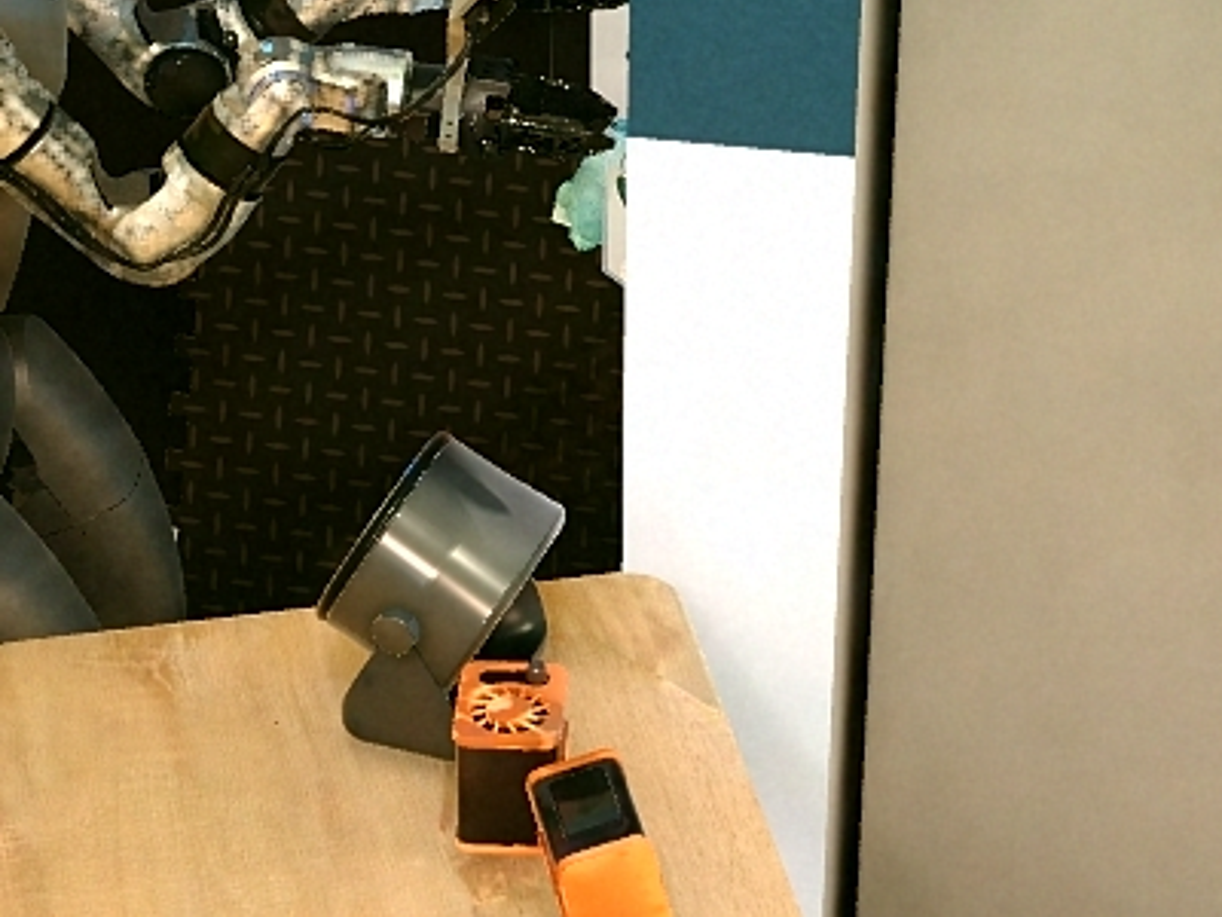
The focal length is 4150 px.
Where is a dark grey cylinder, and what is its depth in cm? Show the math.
Location: (450, 548)
Edges: (356, 739), (525, 485)
Apparent size = sqrt((525 - 356)^2 + (739 - 485)^2) = 305 px
True size ≈ 19.7 cm
Depth = focal length * true size / apparent size = 4150 * 19.7 / 305 = 268.0 cm
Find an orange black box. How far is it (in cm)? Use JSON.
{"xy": [606, 860], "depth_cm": 246.2}
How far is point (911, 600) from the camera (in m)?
2.886
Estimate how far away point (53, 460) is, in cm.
318.9
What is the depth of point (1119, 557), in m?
2.849
